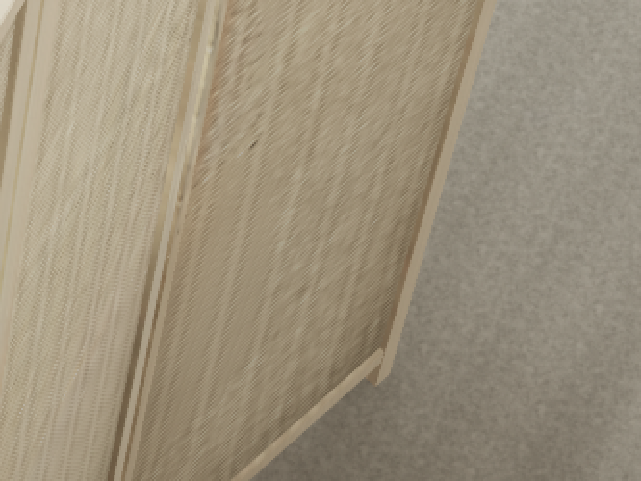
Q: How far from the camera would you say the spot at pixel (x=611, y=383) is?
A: about 5.13m
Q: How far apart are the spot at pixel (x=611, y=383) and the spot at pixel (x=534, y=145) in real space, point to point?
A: about 0.26m
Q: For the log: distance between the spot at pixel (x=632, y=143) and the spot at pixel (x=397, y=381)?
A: about 0.35m
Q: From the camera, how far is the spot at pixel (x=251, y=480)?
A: about 5.04m
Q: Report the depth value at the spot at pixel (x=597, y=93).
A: about 5.28m
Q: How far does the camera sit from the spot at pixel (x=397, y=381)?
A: about 5.10m
